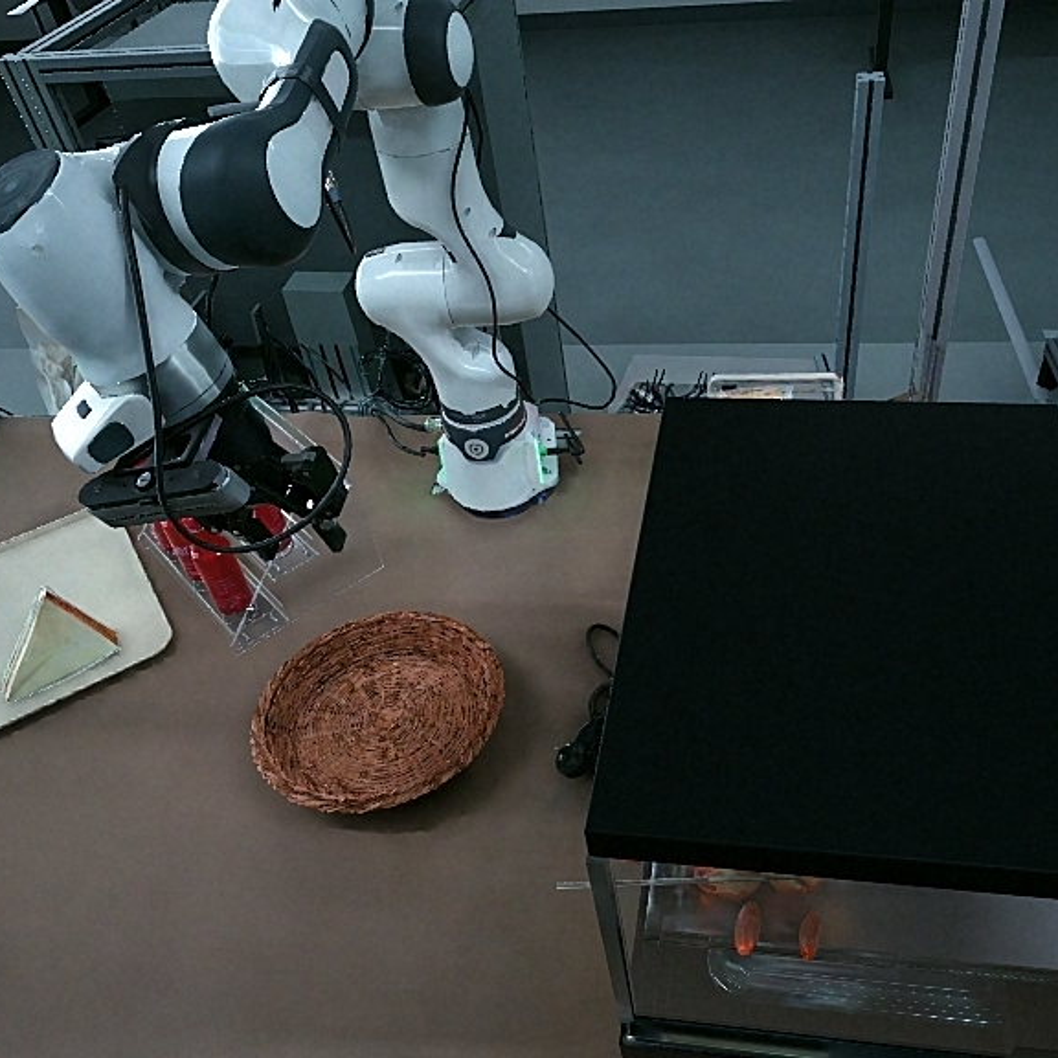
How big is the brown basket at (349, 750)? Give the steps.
Actual size ≈ 29.0 cm
Edges: (262, 771), (495, 655)
Size in pixels = √((495 − 262)² + (771 − 655)²) = 260 px
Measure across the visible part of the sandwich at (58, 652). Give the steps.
Actual size ≈ 12.0 cm
Edges: (33, 694), (84, 611)
Size in pixels = √((84 − 33)² + (694 − 611)²) = 97 px
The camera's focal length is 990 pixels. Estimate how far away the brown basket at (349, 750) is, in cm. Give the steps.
Depth = focal length × actual size ÷ size in pixels = 990 × 29.0 ÷ 260 = 110.4 cm
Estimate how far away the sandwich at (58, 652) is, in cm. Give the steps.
Depth = focal length × actual size ÷ size in pixels = 990 × 12.0 ÷ 97 = 122.5 cm
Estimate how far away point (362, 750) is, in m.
1.162
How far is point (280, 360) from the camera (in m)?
2.250
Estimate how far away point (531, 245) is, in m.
1.249
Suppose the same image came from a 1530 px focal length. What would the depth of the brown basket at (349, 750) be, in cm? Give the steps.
Depth = focal length × actual size ÷ size in pixels = 1530 × 29.0 ÷ 260 = 170.7 cm
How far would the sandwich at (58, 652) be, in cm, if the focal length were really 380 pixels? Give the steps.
Depth = focal length × actual size ÷ size in pixels = 380 × 12.0 ÷ 97 = 47.0 cm
